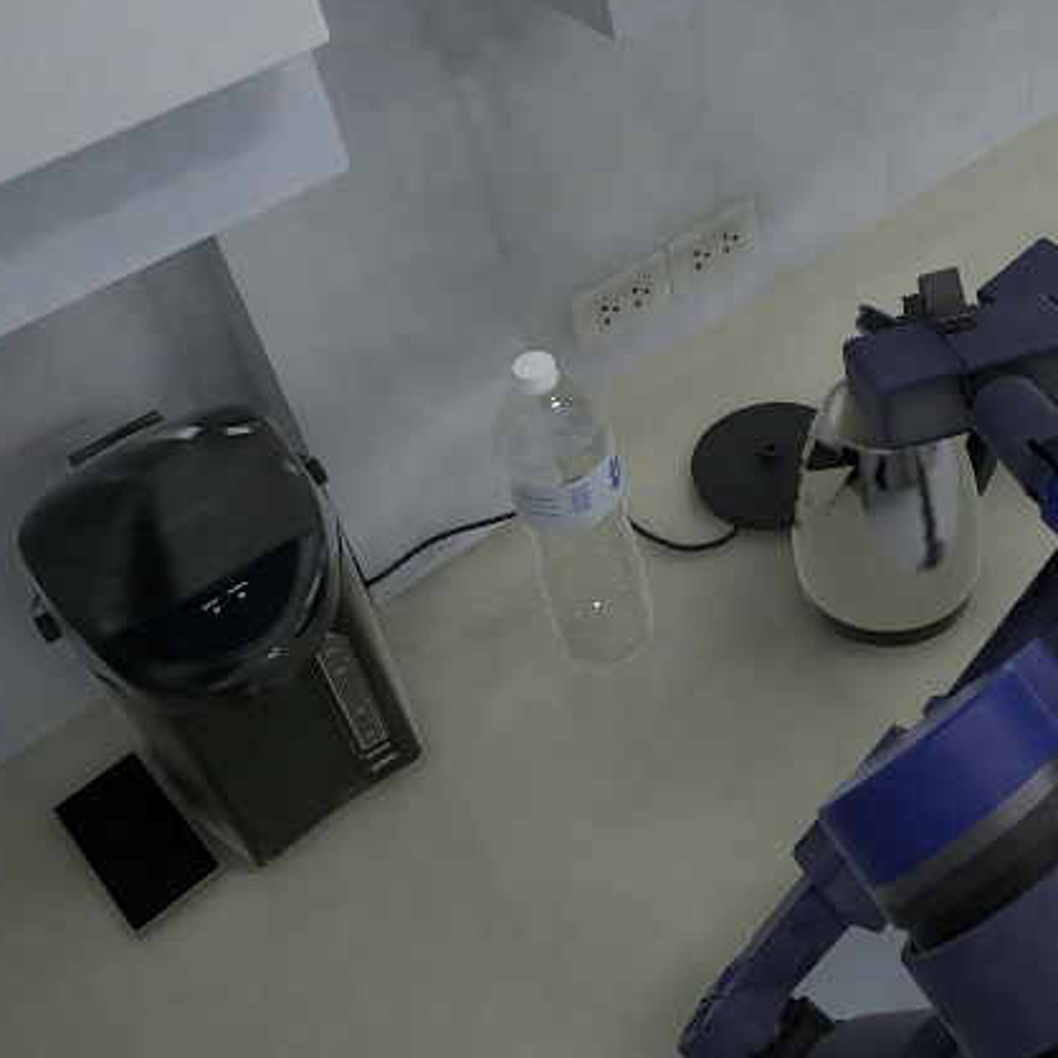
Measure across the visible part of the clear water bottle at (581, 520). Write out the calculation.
True size: about 7.7 cm
Opposite edges: (526, 534), (624, 510)
Size in the image = sqrt((624 - 526)^2 + (534 - 510)^2) = 101 px
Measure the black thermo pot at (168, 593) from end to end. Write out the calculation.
True size: about 34.1 cm
Opposite edges: (102, 438), (355, 796)
Size in the image = sqrt((355 - 102)^2 + (796 - 438)^2) = 438 px
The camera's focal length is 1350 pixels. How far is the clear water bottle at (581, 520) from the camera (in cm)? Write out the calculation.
Depth = focal length * true size / size in the image = 1350 * 7.7 / 101 = 102.9 cm
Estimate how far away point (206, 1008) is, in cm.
96.7
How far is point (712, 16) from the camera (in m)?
1.296
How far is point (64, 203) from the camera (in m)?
0.612
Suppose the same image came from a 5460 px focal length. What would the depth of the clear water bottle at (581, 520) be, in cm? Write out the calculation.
Depth = focal length * true size / size in the image = 5460 * 7.7 / 101 = 416.3 cm
